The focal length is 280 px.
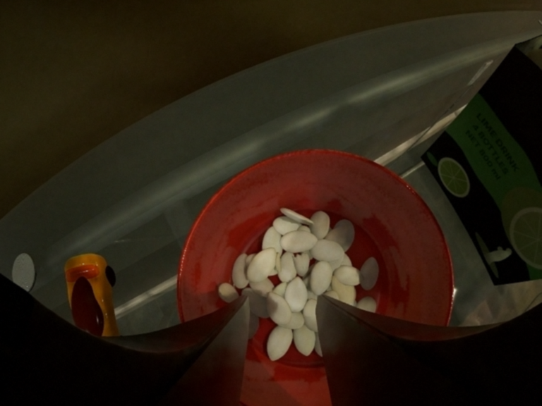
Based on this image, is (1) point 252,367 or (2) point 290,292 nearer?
(1) point 252,367

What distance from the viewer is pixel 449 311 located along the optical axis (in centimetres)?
9.5

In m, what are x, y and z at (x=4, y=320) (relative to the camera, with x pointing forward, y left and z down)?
(0.020, 0.032, 0.014)

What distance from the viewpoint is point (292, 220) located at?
15.4cm

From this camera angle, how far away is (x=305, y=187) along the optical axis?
140 millimetres

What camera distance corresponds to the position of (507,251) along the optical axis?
4.83 inches

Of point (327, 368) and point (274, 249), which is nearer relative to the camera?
point (327, 368)

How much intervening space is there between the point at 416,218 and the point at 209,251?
0.322 feet

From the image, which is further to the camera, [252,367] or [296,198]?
[296,198]

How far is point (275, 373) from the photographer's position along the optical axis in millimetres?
119

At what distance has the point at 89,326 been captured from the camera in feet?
0.387

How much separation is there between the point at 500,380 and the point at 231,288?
0.423 ft

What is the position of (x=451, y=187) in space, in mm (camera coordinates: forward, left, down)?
(155, -119, -10)

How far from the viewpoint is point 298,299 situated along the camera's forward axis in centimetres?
13.7

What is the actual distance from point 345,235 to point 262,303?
5.8cm

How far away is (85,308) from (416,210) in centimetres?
17.9

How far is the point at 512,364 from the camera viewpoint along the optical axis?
0.016m
